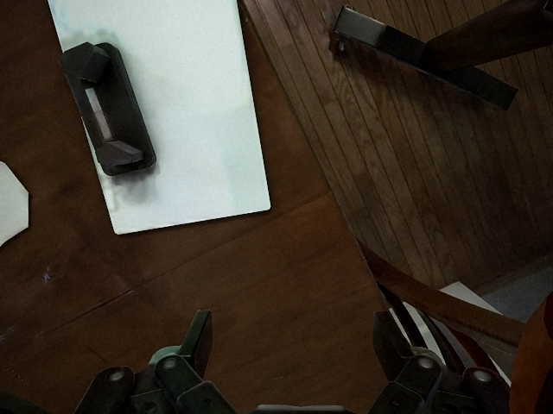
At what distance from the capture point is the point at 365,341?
0.47m

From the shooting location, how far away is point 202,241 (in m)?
0.43

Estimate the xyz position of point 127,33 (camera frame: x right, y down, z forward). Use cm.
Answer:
(-16.5, -19.2, 36.0)

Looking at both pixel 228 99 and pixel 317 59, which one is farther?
pixel 317 59

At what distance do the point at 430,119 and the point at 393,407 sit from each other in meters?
1.23

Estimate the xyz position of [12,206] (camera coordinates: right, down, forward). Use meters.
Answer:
(-0.325, -0.001, 0.401)

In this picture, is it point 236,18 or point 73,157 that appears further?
point 73,157

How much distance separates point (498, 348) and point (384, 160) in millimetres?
939

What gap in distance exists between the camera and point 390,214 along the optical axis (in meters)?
1.23

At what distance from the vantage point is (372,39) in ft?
3.24

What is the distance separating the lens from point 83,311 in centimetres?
44.2

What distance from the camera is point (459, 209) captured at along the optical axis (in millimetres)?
1234

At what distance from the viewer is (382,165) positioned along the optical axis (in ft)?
3.88

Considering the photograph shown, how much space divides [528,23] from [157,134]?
2.308 ft

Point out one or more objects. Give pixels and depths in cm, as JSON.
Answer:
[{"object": "white board", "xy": [151, 156], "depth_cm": 37.8}]

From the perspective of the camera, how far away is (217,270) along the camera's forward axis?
0.44 metres

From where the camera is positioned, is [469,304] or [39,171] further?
[39,171]

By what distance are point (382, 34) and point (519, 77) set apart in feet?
1.81
